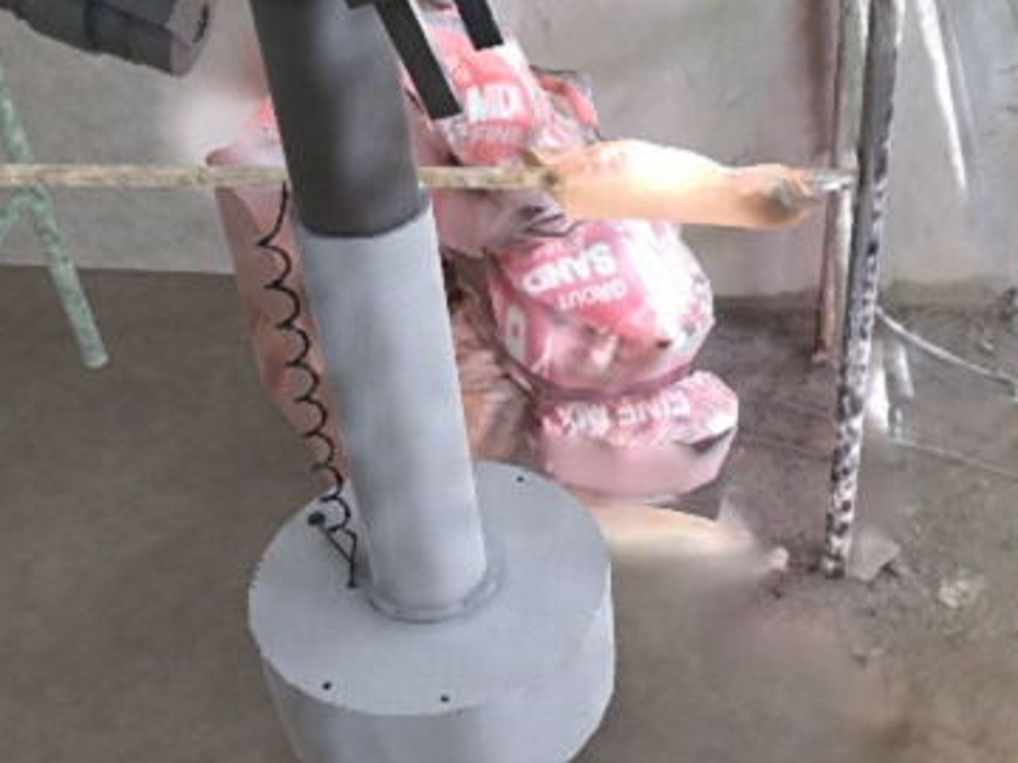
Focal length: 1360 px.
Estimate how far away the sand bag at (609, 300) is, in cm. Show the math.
Physical span ≈ 37.7 cm
Edge pixels: (497, 326), (706, 279)
Span in pixels = √((706 − 497)² + (326 − 279)²) = 214 px
Depth = focal length × physical span / span in pixels = 1360 × 37.7 / 214 = 239.6 cm
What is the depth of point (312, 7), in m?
1.31
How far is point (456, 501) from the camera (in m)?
1.78
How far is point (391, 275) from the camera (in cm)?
151.7
